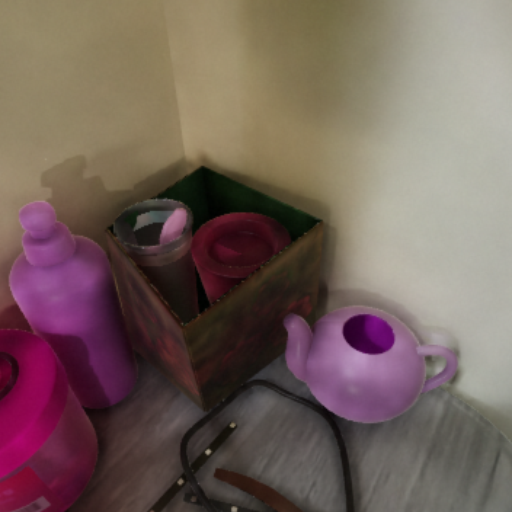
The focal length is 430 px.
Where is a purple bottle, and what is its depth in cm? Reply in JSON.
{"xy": [96, 362], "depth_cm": 30.4}
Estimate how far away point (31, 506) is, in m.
0.26
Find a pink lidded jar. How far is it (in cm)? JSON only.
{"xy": [38, 476], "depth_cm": 25.0}
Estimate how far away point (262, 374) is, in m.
0.36
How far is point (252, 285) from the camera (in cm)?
26.9
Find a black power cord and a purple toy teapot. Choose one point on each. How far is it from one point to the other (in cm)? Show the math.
Black power cord: at (210, 418), depth ≈ 30.9 cm
Purple toy teapot: at (344, 370), depth ≈ 29.3 cm
Offset in the image plane ≈ 9.9 cm
Depth offset = 30.9 - 29.3 = 1.6 cm
Straight-line distance = √(offset in the image plane² + depth offset²) = √(9.9² + 1.6²) = 10.0 cm
